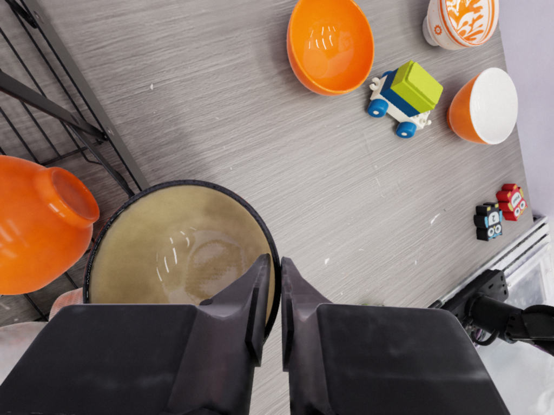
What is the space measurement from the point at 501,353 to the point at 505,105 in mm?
531

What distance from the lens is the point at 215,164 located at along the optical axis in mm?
278

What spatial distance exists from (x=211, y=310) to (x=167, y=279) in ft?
0.462

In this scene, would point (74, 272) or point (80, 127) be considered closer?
point (80, 127)

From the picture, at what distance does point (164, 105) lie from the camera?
0.255 meters

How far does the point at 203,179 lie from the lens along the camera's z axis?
27.4 centimetres

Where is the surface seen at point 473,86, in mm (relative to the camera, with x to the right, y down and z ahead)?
(296, -183, 333)

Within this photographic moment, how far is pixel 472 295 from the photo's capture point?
0.426 metres

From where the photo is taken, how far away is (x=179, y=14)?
0.833 ft

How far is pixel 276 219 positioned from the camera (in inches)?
12.15

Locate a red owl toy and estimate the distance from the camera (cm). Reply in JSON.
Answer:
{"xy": [509, 208], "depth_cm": 44.6}

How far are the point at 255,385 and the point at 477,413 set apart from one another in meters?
0.377

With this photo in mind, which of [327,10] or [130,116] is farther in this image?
[327,10]

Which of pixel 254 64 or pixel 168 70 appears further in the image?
pixel 254 64

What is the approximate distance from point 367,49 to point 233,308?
338mm

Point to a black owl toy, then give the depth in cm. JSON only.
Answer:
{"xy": [486, 227], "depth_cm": 42.8}

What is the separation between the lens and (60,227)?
6.44 inches

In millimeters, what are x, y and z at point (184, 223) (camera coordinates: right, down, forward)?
(-76, 14, 182)

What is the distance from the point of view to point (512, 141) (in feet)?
1.518
